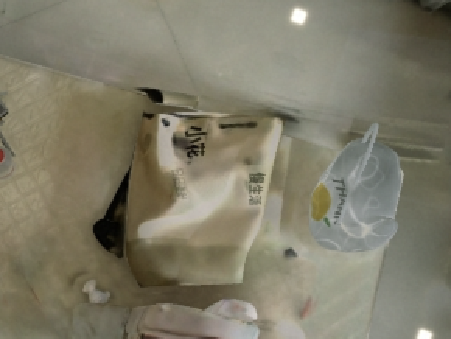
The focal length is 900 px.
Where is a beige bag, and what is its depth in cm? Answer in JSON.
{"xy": [216, 221], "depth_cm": 204.4}
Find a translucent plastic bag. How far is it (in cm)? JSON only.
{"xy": [372, 173], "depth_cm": 201.1}
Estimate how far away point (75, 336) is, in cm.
206.8
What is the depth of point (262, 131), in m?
2.128
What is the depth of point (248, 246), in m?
2.016
